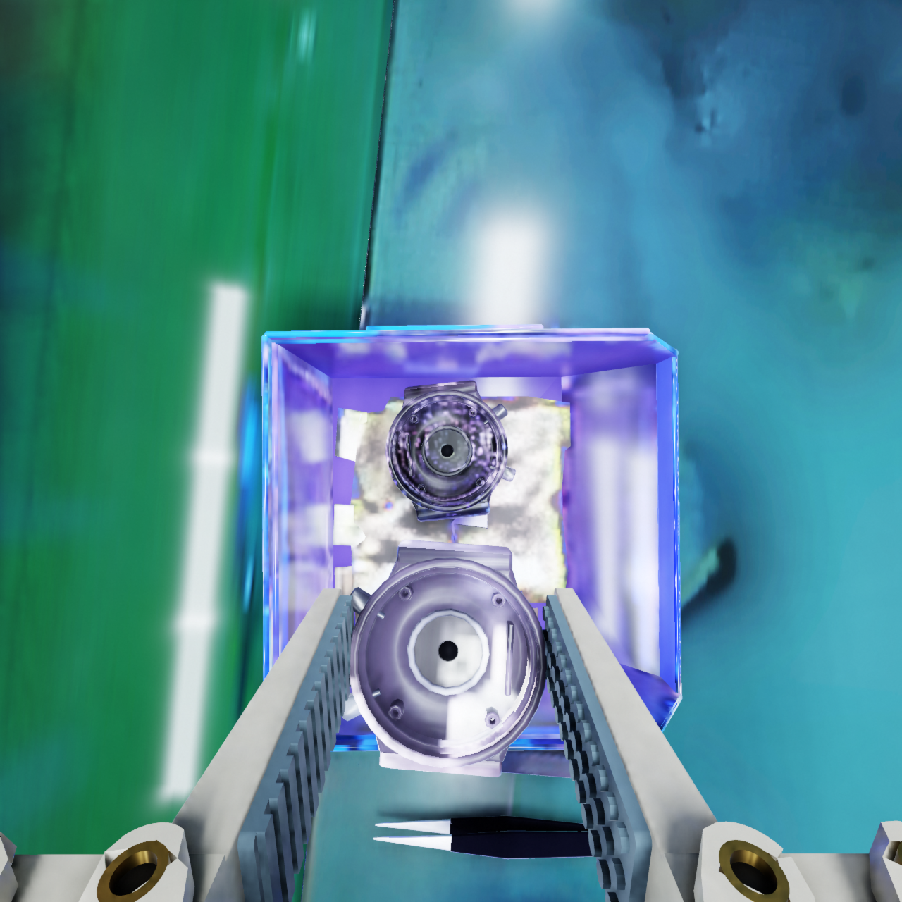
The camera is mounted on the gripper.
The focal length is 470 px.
The black tweezers, relative to the gripper: left side or right side? Return JSON.
=> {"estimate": "right"}
From the end effector's own viewpoint, up or down to point at the black tweezers? Return JSON.
=> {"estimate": "down"}
How much distance separates the camera from the black tweezers? Measure in cm. Roughly is fine. Return JSON.
=> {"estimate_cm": 18}
